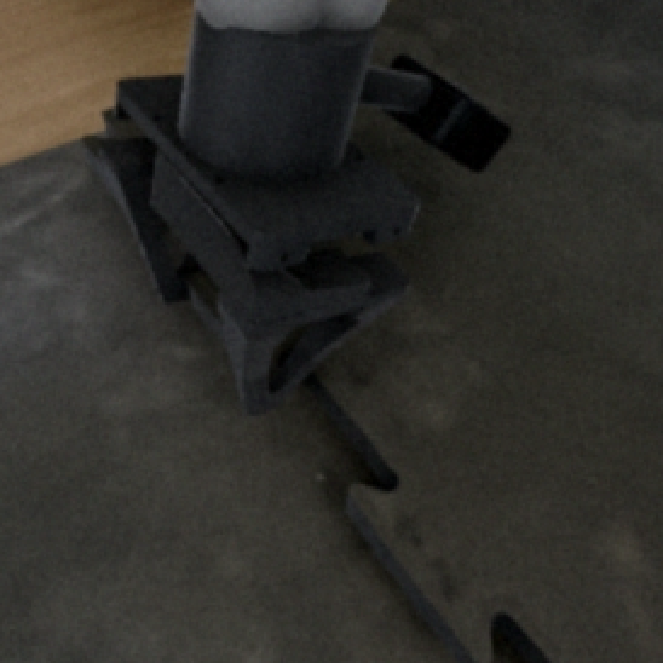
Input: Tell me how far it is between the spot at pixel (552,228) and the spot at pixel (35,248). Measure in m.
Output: 0.260 m
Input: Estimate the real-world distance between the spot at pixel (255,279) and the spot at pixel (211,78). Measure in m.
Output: 0.061 m
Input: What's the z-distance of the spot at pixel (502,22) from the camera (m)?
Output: 0.453 m
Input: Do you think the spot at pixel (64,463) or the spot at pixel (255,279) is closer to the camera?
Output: the spot at pixel (255,279)
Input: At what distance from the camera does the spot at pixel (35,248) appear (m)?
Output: 0.392 m
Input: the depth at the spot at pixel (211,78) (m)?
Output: 0.219 m
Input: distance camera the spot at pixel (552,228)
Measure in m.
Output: 0.348 m
